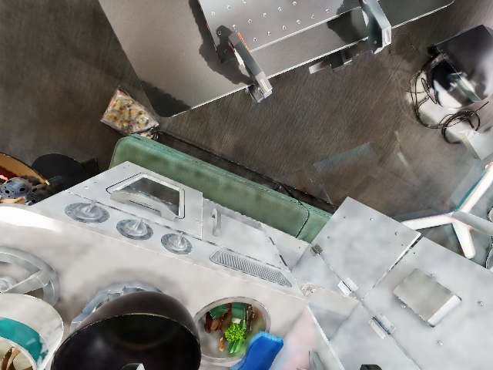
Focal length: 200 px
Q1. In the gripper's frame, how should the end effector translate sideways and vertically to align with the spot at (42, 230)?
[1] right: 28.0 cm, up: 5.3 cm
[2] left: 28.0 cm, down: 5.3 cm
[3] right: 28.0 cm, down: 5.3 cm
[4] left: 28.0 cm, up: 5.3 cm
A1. [2] left: 28.0 cm, down: 5.3 cm

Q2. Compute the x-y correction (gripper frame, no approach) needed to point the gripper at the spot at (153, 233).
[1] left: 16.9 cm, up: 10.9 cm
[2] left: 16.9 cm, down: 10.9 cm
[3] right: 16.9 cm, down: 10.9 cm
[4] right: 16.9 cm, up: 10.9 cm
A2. [2] left: 16.9 cm, down: 10.9 cm

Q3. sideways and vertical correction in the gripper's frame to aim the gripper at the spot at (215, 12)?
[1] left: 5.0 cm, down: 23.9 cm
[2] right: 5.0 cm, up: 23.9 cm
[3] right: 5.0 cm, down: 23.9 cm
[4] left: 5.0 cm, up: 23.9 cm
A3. [4] left: 5.0 cm, up: 23.9 cm

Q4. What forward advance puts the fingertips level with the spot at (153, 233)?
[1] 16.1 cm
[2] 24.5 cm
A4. [2] 24.5 cm

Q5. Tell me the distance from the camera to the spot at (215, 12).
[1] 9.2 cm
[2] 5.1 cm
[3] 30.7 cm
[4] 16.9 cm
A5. [3] 30.7 cm

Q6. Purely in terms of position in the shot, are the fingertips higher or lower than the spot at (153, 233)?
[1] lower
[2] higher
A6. [1] lower

